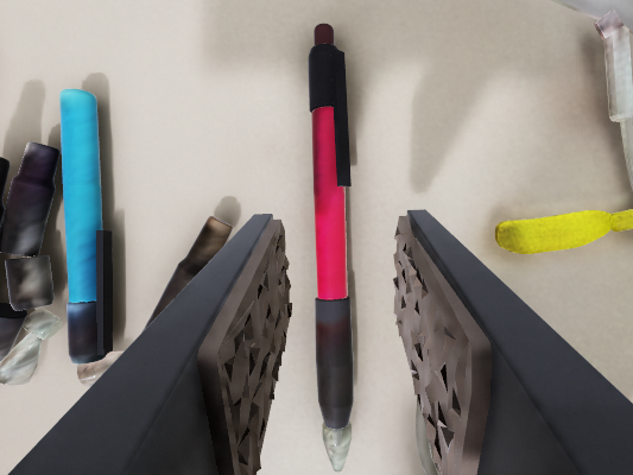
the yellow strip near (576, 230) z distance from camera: 5 inches
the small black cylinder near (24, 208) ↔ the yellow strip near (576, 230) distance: 7 inches
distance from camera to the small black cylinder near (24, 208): 5 inches
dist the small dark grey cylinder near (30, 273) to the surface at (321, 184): 4 inches
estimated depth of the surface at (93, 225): 5 inches
